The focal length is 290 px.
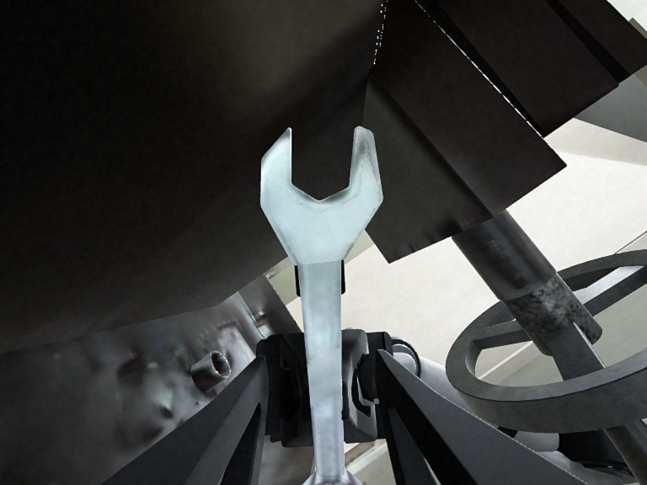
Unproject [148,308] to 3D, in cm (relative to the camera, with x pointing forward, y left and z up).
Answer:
(20.6, 12.3, -4.6)

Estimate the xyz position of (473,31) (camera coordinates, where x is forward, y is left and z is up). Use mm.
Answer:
(112, -58, 81)

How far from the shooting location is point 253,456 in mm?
83

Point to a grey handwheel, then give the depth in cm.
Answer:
(566, 311), 15.2 cm

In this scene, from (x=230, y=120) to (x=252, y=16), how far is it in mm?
31

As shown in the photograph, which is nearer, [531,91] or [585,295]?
[531,91]

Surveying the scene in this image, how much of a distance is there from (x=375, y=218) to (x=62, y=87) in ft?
0.747

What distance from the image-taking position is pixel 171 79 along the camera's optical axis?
0.224 feet

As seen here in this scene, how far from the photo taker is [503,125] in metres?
0.106

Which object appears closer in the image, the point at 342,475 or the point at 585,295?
the point at 342,475

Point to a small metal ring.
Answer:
[216, 366]

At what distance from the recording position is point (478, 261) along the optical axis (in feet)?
0.550

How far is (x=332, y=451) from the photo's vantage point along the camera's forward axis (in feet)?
0.439

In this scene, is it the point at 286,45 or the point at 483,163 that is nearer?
the point at 286,45

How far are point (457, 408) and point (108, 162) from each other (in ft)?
0.341

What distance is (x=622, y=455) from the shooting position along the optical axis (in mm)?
112

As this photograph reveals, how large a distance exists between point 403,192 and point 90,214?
13.8cm

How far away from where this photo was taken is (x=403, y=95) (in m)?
0.111

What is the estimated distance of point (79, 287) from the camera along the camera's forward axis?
125 millimetres

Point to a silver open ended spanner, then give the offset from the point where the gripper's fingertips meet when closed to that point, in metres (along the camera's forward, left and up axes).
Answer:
(331, 235), offset (-0.001, -0.004, 0.047)
